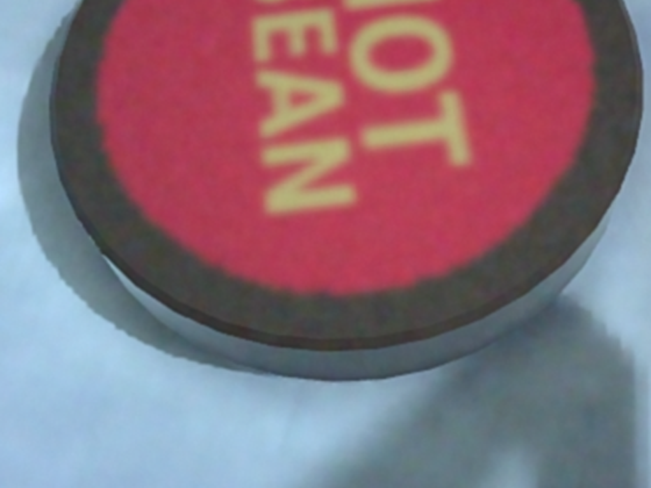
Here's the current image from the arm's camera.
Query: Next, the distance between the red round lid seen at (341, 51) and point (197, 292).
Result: about 1.3 inches
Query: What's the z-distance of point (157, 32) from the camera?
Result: about 5.0 inches
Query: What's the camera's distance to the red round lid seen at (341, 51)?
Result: about 4.8 inches
